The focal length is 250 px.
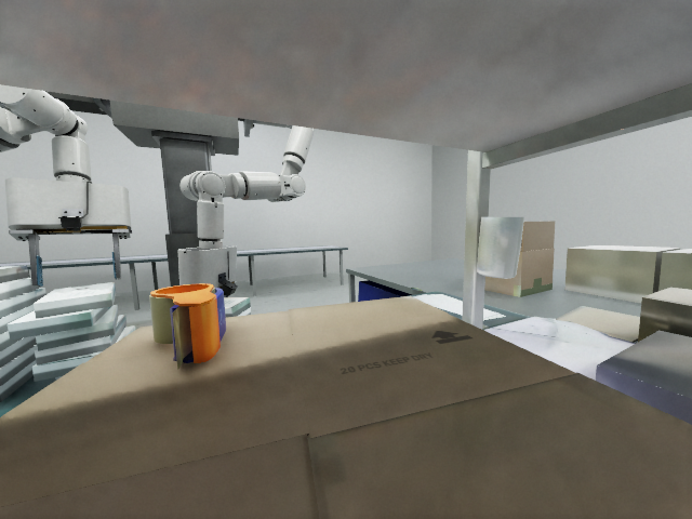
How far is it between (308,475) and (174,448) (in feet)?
0.29

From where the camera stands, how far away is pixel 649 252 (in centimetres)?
79.8

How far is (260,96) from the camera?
28.3cm

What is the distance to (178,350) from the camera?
0.24 metres

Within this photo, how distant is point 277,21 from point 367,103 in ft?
0.47

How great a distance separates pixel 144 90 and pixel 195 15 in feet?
0.45

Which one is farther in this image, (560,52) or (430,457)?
(560,52)

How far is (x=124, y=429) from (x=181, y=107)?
329mm

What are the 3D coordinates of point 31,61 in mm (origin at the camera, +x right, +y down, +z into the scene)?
(-271, -171, 216)

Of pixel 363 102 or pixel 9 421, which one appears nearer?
pixel 9 421

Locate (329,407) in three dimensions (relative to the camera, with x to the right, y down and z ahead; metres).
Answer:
(-0.012, 0.110, 0.186)

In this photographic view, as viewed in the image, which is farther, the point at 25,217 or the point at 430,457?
the point at 25,217

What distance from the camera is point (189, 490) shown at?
128 mm

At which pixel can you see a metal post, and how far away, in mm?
(477, 197), 538 mm

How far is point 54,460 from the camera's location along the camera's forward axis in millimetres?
149

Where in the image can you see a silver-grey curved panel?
[505, 239]

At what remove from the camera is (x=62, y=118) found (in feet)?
1.56

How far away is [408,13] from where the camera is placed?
0.18 meters

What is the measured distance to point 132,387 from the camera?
21.9 cm
